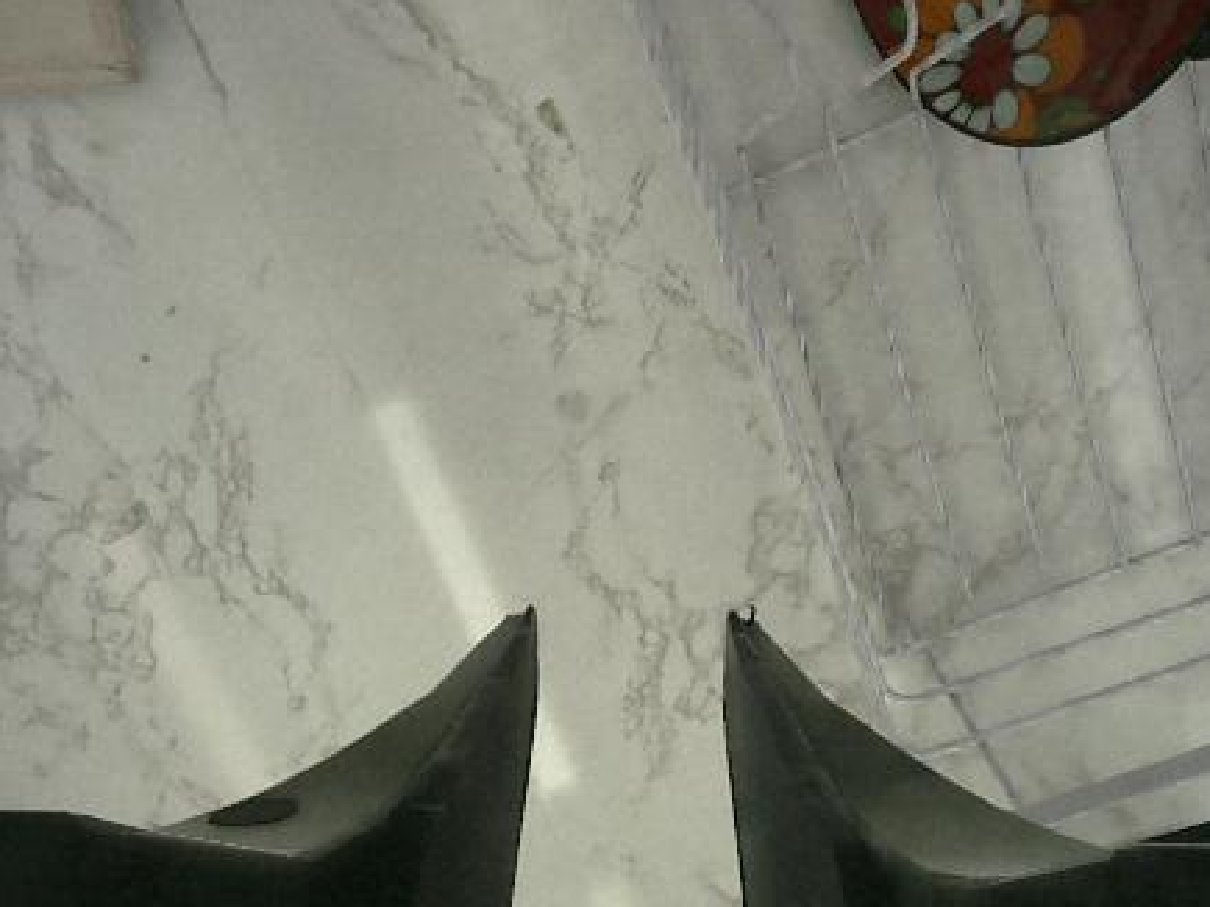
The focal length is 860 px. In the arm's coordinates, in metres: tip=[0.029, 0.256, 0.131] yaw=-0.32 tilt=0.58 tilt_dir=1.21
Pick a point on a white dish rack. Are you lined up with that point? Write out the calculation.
White dish rack: at (696, 146)
Going straight down, the gripper lands at: (623, 401)
Gap right in the picture: about 0.020 m
Gap up in the picture: about 0.086 m
Picture right, in the arm's axes = (cos(yaw), sin(yaw)) = (cos(-0.32), sin(-0.32)) = (0.949, -0.315)
Picture up, in the arm's axes = (-sin(yaw), cos(yaw)) = (0.315, 0.949)
Move = gap right * picture right + gap up * picture up = 0.020 * (0.949, -0.315) + 0.086 * (0.315, 0.949) = (0.046, 0.075) m
Target = tip + move = (0.029, 0.256) + (0.046, 0.075) = (0.075, 0.331) m
Length of the move = sqrt(0.046^2 + 0.075^2) = 0.088 m
Lined up (within 0.02 m)? 0.088 >= 0.02, so no
